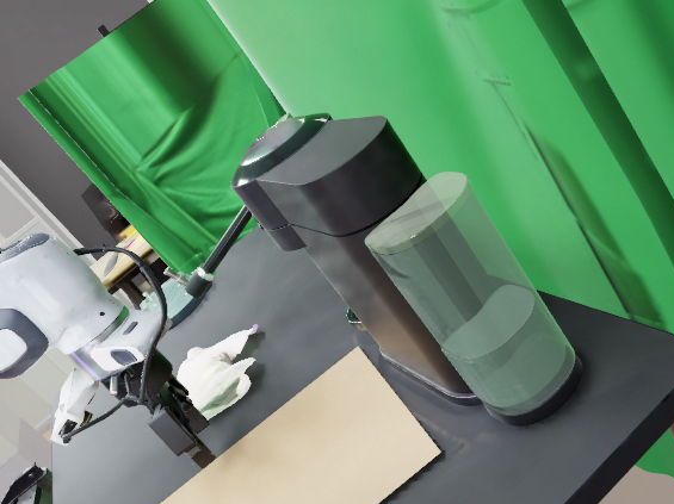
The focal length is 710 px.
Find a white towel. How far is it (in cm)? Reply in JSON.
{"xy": [206, 369], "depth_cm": 113.7}
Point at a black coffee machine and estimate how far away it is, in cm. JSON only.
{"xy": [303, 172], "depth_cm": 66.0}
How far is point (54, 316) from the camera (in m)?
0.790
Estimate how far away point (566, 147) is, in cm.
72.5
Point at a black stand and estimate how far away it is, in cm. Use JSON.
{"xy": [201, 285], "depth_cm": 113.1}
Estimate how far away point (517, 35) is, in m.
0.668
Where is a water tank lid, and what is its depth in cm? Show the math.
Pixel: (401, 232)
Edge pixels: (379, 253), (465, 175)
Apparent size = sqrt((465 - 379)**2 + (253 - 175)**2) = 116 px
Actual size ~ 9.9 cm
Distance from the camera = focal length * actual size / apparent size = 710 * 9.9 / 116 = 60.6 cm
